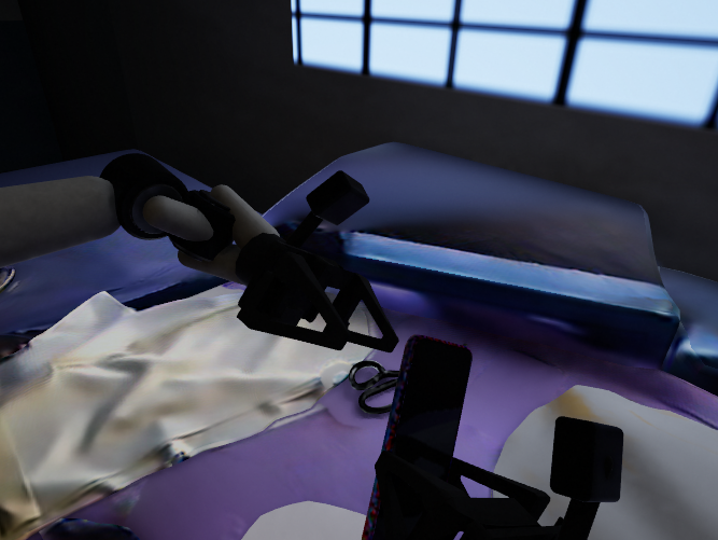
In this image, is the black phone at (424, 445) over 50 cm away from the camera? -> No
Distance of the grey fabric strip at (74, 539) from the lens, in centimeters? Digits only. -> 47.5
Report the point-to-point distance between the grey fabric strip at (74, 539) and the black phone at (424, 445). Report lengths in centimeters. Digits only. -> 36.9
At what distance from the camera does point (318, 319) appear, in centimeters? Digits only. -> 81.3
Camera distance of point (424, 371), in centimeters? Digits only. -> 37.0
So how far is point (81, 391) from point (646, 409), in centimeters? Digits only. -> 71.7
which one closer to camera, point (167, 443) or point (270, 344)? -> point (167, 443)
